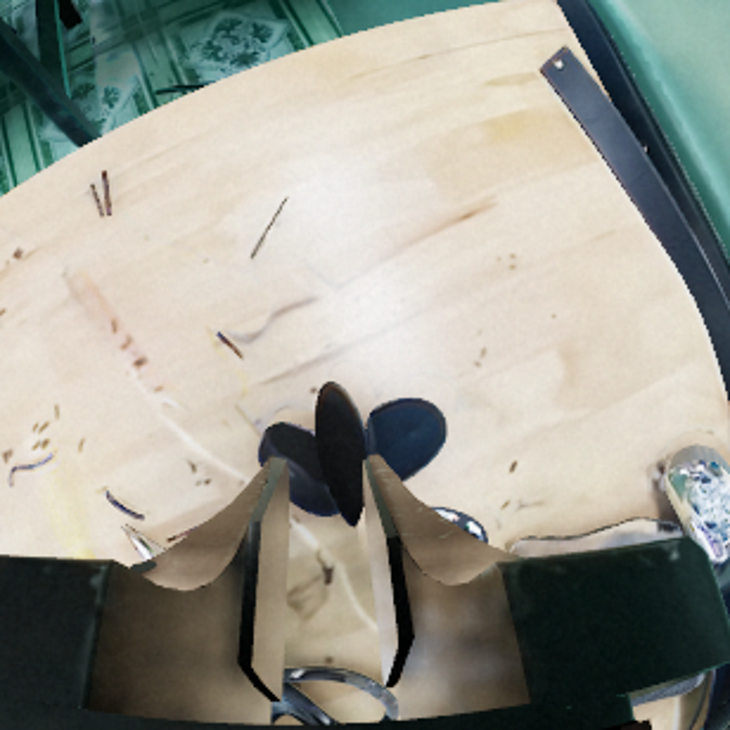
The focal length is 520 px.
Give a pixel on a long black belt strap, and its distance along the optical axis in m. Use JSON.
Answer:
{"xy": [626, 117], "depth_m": 0.251}

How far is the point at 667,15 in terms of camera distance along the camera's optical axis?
22.6 cm

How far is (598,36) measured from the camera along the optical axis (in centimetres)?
24.2

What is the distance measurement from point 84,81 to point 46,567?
1.046 m

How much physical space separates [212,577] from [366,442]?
147 millimetres

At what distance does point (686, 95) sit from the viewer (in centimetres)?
24.8

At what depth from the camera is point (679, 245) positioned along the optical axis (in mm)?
245

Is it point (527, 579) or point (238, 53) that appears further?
point (238, 53)

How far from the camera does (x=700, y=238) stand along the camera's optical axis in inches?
9.59

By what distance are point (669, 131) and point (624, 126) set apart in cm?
7.0

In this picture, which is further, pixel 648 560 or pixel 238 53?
pixel 238 53

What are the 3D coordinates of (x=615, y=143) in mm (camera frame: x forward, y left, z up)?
(245, -136, 122)

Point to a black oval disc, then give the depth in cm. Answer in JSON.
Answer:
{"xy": [337, 439], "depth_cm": 21.5}

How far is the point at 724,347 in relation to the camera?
0.244m

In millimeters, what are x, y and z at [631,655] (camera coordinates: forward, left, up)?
(30, -20, -21)

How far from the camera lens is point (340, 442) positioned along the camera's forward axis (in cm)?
21.5

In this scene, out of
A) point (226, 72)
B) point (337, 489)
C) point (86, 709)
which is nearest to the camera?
point (86, 709)

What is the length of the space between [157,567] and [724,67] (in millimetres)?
335

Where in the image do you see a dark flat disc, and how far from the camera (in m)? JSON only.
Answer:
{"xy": [411, 442], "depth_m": 0.216}

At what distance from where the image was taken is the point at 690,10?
0.683 ft
